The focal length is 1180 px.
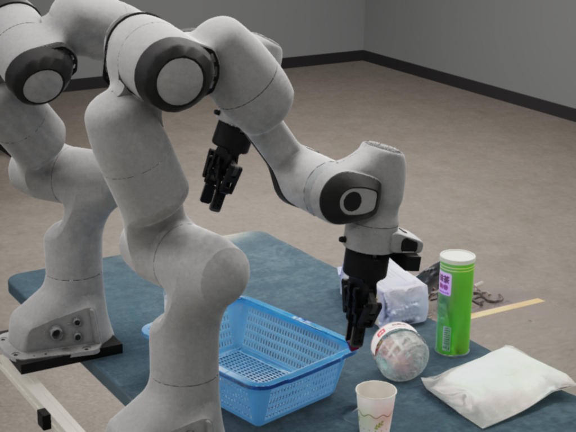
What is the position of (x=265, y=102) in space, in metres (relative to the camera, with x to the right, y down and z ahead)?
(-0.032, -0.165, 1.721)

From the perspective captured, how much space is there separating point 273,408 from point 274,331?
26.1 centimetres

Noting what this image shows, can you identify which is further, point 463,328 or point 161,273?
point 463,328

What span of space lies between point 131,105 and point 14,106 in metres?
0.428

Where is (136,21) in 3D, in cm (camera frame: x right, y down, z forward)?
(-21.3, -27.4, 166.9)

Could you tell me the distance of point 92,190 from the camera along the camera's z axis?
2.162 m

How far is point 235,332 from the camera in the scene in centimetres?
232.6

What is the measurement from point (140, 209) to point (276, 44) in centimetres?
64.8

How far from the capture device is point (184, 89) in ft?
5.227

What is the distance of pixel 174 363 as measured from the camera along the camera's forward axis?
5.997 ft

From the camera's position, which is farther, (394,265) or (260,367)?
(394,265)

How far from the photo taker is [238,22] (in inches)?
66.82

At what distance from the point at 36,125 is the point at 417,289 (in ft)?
2.829

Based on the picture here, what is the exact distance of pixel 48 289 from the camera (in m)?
2.272

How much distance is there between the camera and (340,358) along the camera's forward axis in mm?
2072

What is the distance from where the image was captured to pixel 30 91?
1.916 meters

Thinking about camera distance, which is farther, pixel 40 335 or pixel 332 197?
pixel 40 335
